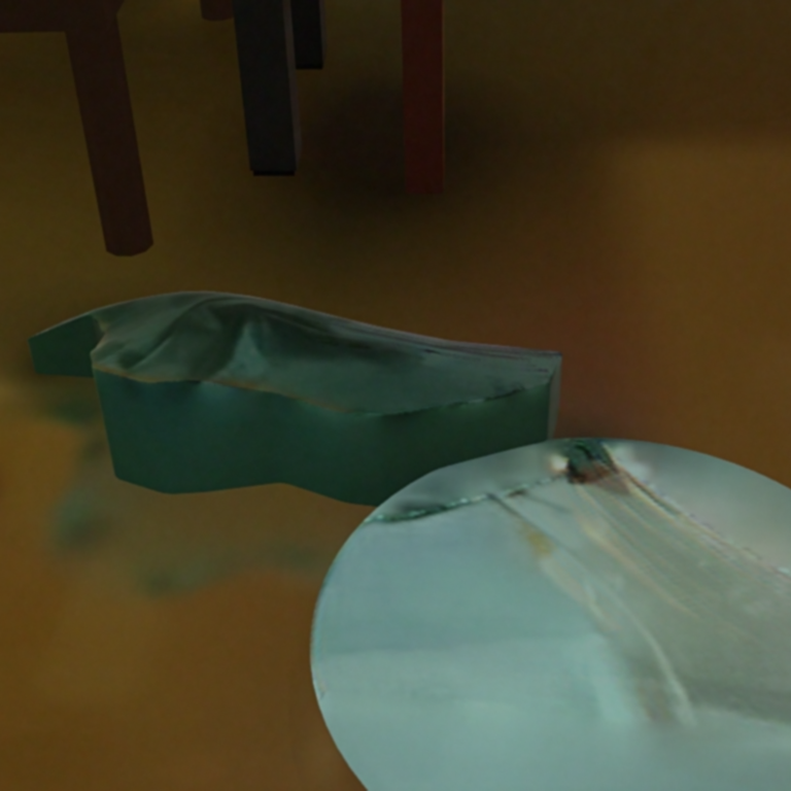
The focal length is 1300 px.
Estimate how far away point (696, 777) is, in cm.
74.5
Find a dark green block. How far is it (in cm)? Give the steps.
Pixel: (164, 413)
Opposite edges: (95, 387), (558, 415)
Span in the image = √((558 − 95)² + (415 − 387)²) = 464 px
Actual span ≈ 34.5 cm
Depth = focal length × actual span ÷ span in the image = 1300 × 34.5 ÷ 464 = 96.7 cm
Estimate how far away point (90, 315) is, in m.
1.09
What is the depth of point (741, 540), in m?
0.90
